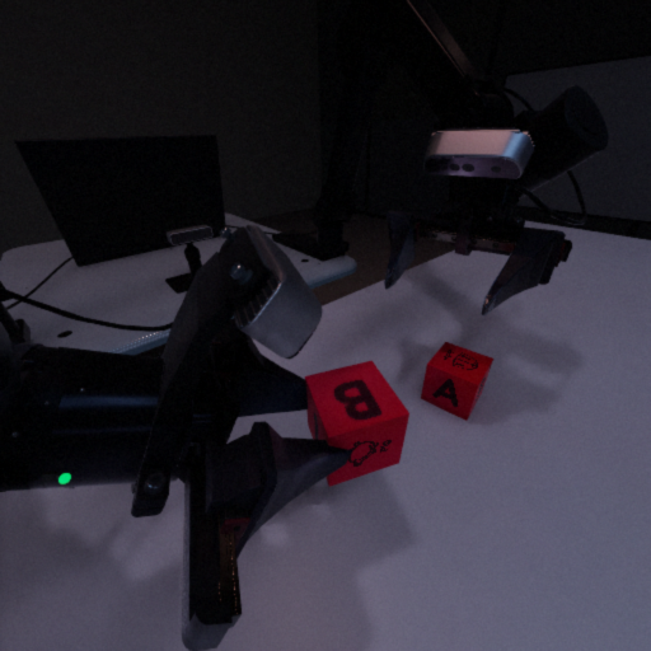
<question>Give me the range from the camera to pixel (x=462, y=406). I need it in meters. No need to be exact. Leave out the unit.</question>
<answer>0.30</answer>
<question>Does pixel (x=79, y=563) sit beyond the 0.085m mark from the camera?</question>
<answer>Yes.</answer>
<question>Give me the direct distance from pixel (x=462, y=406) to pixel (x=205, y=553). I need it in meters. No need to be exact. Leave out the unit.</question>
<answer>0.27</answer>
<question>Give me the depth of pixel (x=168, y=576). I need it in meters. No need to be exact. Leave out the unit.</question>
<answer>0.21</answer>
<question>What's the camera's distance to pixel (x=205, y=553)? I need it in meters. No need to be exact. Leave out the unit.</question>
<answer>0.11</answer>
<question>Farther one, pixel (x=158, y=317) or pixel (x=179, y=499)?</question>
<answer>pixel (x=158, y=317)</answer>
<question>How far off is pixel (x=121, y=169) from whoever took this picture? I need it in meters. No need to be exact. Leave out the unit.</question>
<answer>0.66</answer>
<question>how far pixel (x=121, y=169) from pixel (x=168, y=576)
I need it in meters. No need to be exact. Leave out the unit.</question>
<answer>0.77</answer>
